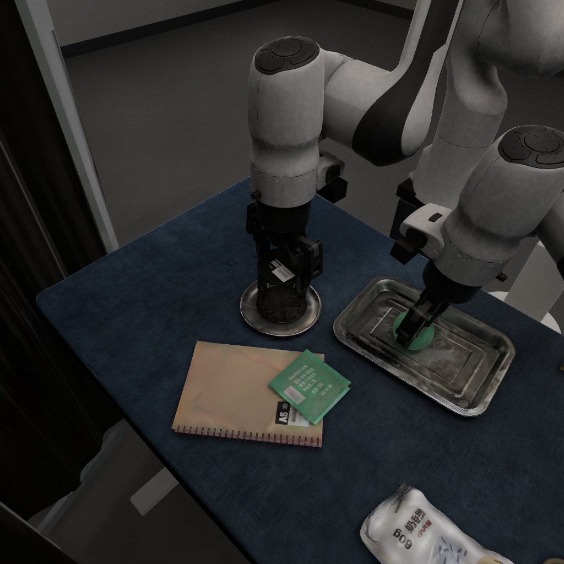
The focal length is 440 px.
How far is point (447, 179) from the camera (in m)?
0.898
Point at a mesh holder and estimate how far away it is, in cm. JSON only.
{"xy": [276, 264], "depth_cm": 70.0}
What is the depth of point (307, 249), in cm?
59.9
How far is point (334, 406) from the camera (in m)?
0.639
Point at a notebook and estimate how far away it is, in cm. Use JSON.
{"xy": [236, 408], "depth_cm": 62.0}
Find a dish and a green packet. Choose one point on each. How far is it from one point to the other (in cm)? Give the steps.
Dish: at (312, 311), depth ≈ 75.6 cm
Green packet: at (302, 391), depth ≈ 63.1 cm
Offset in the image plane ≈ 10.9 cm
Depth offset = 75.6 − 63.1 = 12.5 cm
Distance = √(offset in the image plane² + depth offset²) = √(10.9² + 12.5²) = 16.6 cm
